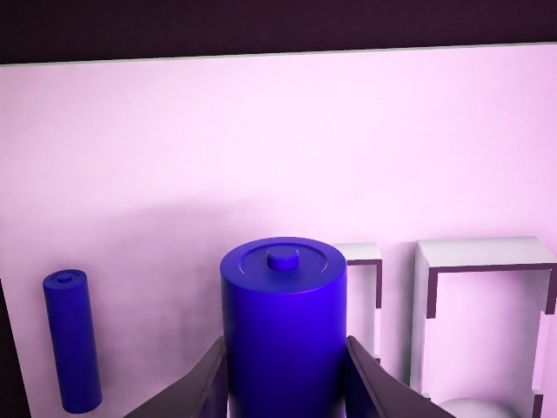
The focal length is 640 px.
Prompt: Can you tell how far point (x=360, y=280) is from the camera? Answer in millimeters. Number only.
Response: 216

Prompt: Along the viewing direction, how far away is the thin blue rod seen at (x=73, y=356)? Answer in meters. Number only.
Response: 0.212

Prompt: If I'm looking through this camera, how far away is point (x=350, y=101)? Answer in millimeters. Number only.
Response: 195

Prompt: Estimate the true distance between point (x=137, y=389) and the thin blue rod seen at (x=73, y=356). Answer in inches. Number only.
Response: 1.3

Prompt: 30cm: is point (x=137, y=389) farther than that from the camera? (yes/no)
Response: no

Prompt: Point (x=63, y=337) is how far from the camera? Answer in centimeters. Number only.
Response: 21.0

